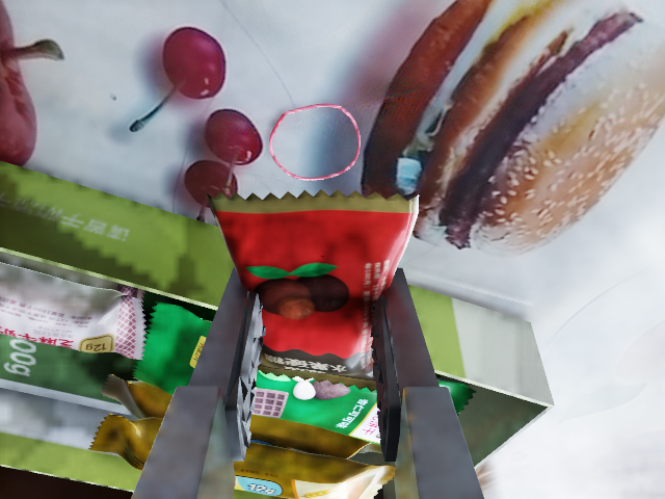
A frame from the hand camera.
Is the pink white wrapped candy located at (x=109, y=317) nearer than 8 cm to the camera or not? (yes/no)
no
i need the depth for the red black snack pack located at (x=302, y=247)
11.1 cm
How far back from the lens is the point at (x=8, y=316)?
18.2 cm
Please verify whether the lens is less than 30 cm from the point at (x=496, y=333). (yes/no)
yes
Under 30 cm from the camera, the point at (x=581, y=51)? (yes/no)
yes
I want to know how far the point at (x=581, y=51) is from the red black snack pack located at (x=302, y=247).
10.4 cm
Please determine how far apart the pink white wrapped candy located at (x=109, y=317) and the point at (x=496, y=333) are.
14.6 cm
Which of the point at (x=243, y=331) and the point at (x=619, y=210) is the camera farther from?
the point at (x=619, y=210)
